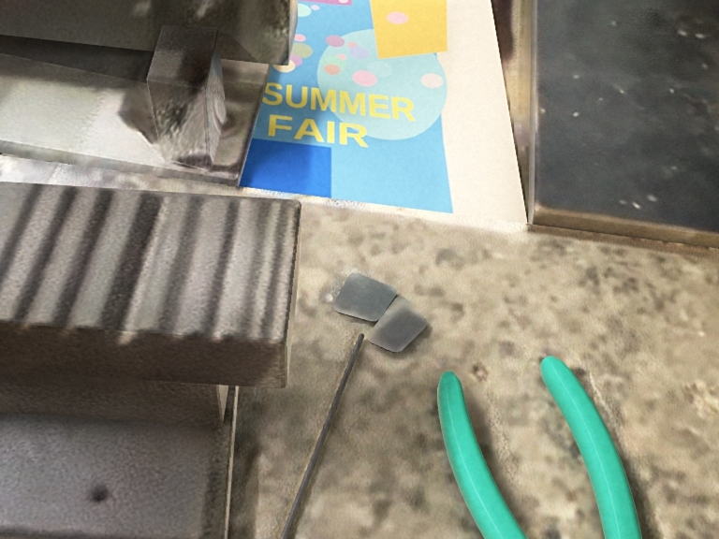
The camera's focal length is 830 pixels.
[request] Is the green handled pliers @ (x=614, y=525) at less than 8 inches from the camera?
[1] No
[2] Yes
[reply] [1]
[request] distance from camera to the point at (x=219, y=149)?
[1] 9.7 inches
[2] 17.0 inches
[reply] [2]
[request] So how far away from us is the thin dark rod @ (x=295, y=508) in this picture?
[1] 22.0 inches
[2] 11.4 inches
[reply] [2]
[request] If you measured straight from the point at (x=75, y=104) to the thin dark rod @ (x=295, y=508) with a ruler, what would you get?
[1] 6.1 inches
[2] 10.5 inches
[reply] [2]
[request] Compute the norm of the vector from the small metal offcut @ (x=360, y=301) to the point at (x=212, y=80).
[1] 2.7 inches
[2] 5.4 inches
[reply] [2]
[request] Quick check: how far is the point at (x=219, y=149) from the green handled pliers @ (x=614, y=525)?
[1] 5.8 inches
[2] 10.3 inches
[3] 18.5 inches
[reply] [2]
